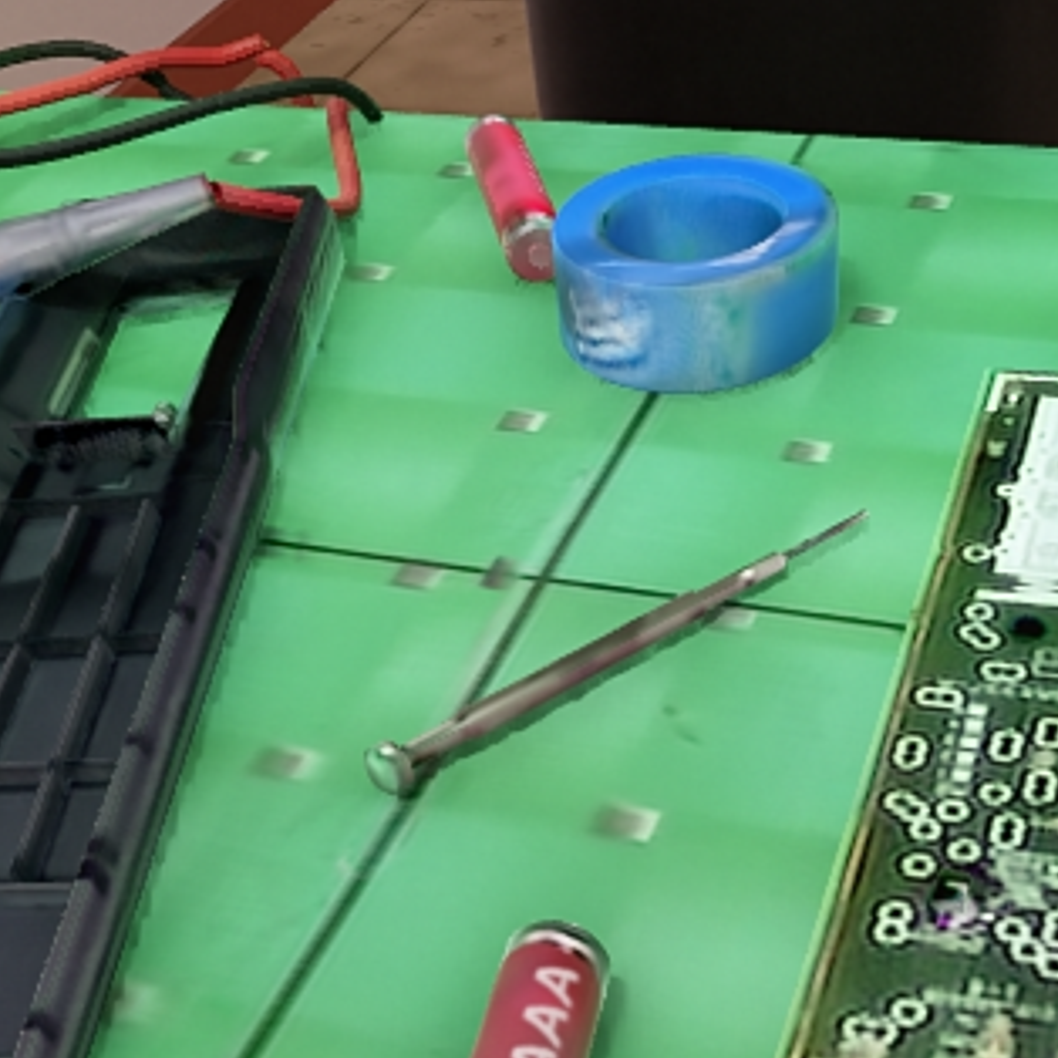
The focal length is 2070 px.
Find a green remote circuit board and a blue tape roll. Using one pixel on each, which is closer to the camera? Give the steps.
Green remote circuit board: pixel (985, 955), depth ≈ 19.3 cm
Blue tape roll: pixel (722, 234), depth ≈ 30.5 cm
Comparison: 19.3 < 30.5
Closer to the camera: green remote circuit board
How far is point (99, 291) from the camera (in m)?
0.32
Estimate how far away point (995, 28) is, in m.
0.42
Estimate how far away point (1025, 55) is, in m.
0.43
